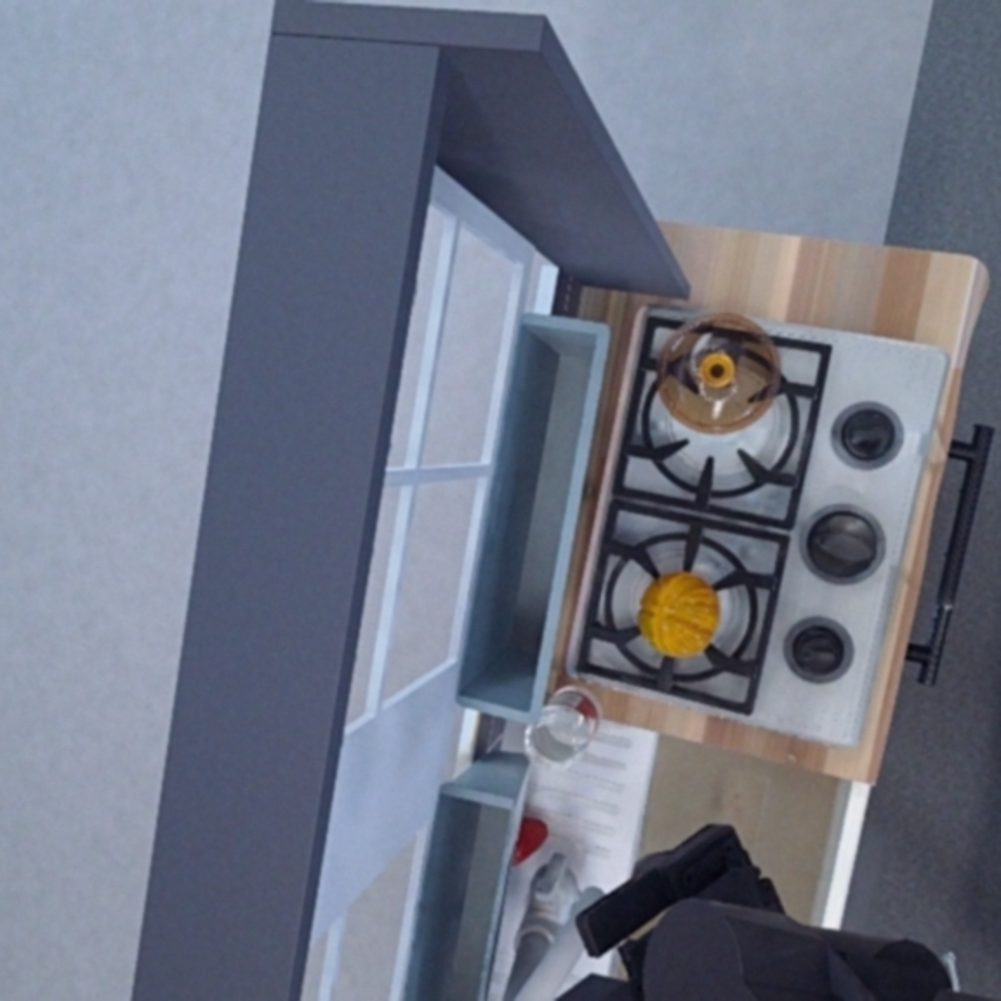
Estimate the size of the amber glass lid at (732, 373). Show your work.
Actual size ≈ 8.8 cm
Endpoints: (655, 373), (781, 373)
Size in pixels = 781 − 655 = 126 px
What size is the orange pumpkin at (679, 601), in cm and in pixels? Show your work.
Actual size ≈ 6.0 cm
Endpoints: (679, 572), (679, 656)
Size in pixels = 656 − 572 = 84 px
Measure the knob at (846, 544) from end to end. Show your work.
Actual size ≈ 4.8 cm
Endpoints: (806, 544), (877, 544)
Size in pixels = 877 − 806 = 71 px
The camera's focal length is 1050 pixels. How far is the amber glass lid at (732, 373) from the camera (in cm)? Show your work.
Distance = focal length × actual size / size in pixels = 1050 × 8.8 / 126 = 73.3 cm
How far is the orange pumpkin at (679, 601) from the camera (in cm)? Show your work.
Distance = focal length × actual size / size in pixels = 1050 × 6.0 / 84 = 75.0 cm
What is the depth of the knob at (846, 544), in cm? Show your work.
Distance = focal length × actual size / size in pixels = 1050 × 4.8 / 71 = 71.0 cm
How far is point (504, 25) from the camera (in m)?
0.296
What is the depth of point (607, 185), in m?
0.447
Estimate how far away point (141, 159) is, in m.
1.523
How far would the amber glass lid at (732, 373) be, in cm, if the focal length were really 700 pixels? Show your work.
Distance = focal length × actual size / size in pixels = 700 × 8.8 / 126 = 48.9 cm
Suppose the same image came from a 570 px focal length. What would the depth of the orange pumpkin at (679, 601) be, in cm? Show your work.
Distance = focal length × actual size / size in pixels = 570 × 6.0 / 84 = 40.7 cm
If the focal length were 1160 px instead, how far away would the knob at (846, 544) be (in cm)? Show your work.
Distance = focal length × actual size / size in pixels = 1160 × 4.8 / 71 = 78.4 cm
